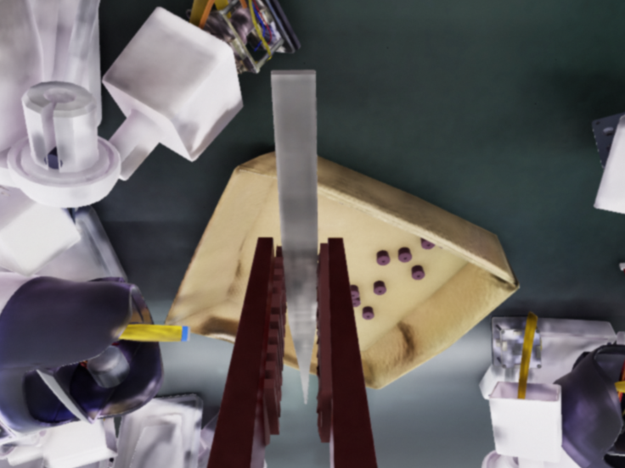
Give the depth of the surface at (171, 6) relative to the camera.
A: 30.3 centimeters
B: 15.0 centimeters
A
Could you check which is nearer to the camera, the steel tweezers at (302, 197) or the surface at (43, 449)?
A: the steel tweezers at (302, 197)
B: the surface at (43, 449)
A
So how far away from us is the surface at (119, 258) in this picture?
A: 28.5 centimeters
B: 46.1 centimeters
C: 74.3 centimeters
B
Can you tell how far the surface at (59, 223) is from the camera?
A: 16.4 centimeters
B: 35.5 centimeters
B
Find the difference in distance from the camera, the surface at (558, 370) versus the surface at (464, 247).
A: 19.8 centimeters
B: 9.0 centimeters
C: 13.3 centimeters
C
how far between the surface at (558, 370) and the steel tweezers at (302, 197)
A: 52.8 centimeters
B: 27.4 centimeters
A
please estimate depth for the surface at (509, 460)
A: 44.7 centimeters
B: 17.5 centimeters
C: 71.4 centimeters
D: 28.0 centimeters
A
